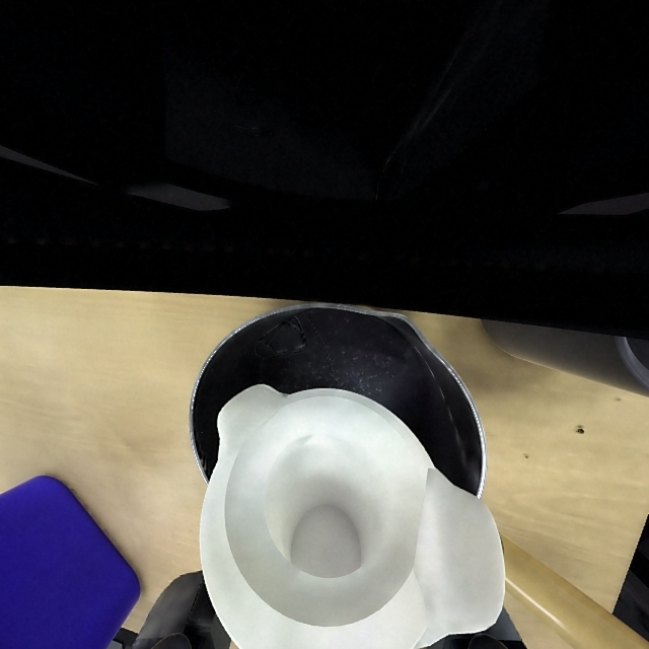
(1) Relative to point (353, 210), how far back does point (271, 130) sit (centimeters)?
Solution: It's 5.7 cm deeper.
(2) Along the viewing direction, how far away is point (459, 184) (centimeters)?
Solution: It's about 10.0 cm away.
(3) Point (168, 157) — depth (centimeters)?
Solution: I'd estimate 6.7 cm.
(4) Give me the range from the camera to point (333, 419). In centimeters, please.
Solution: Estimated at 9.4 cm.
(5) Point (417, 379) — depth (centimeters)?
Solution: That's 16.4 cm.
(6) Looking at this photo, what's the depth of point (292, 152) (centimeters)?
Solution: Depth: 7.7 cm.
